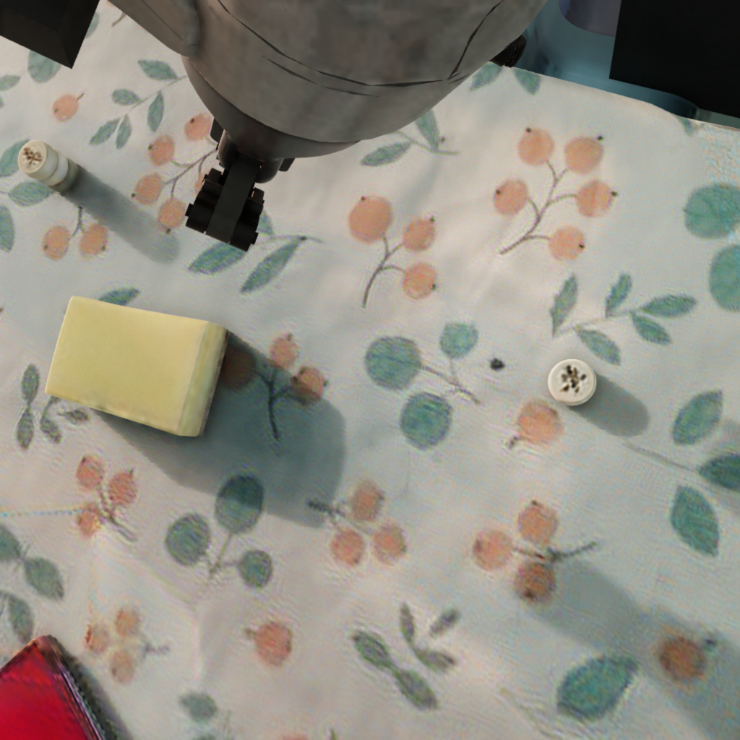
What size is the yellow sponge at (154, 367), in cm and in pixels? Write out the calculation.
Physical size ≈ 10.3 cm
Endpoints: (57, 341), (215, 384)
Apparent size = √((215 − 57)² + (384 − 341)²) = 164 px
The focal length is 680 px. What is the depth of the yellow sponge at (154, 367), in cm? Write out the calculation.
Distance = focal length × physical size / apparent size = 680 × 10.3 / 164 = 42.7 cm
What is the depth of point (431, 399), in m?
0.389
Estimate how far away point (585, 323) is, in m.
0.373
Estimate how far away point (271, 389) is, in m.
0.414
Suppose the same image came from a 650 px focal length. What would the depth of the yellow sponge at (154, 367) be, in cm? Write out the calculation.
Distance = focal length × physical size / apparent size = 650 × 10.3 / 164 = 40.8 cm
